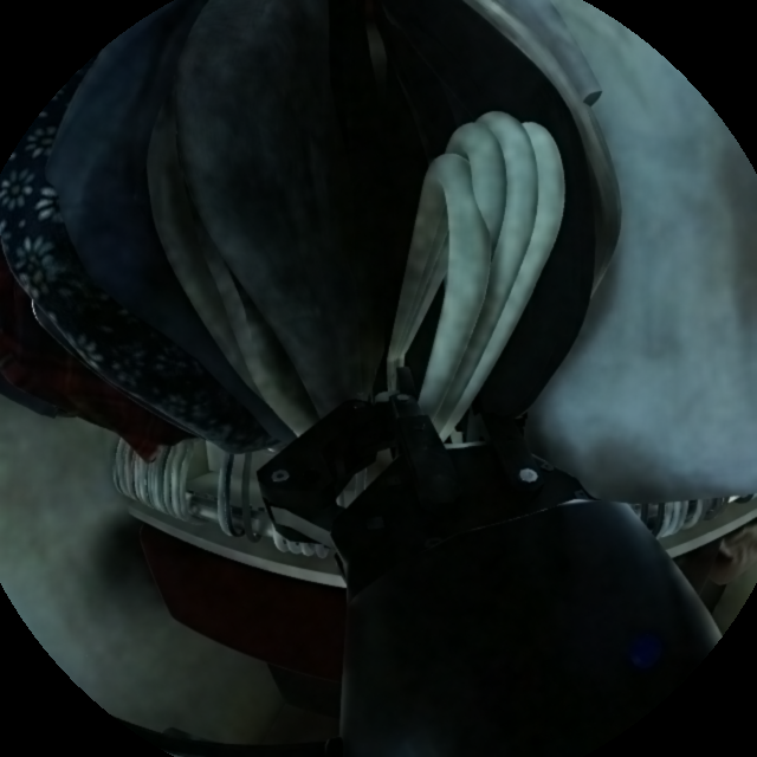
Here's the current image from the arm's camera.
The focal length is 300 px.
Input: Is the separation between the surface at (136, 434) and the tool tip below 17 in? Answer yes or no.
Output: yes
Input: Are my fingertips within 19 in of the surface at (128, 406)? Answer yes or no.
Output: yes
Input: Which way and how far, on each of its three axes, should the hand travel to reach the surface at (399, 310)? Give it in inches.
Output: 0.5 in to the left / 1.3 in up / 2.3 in forward
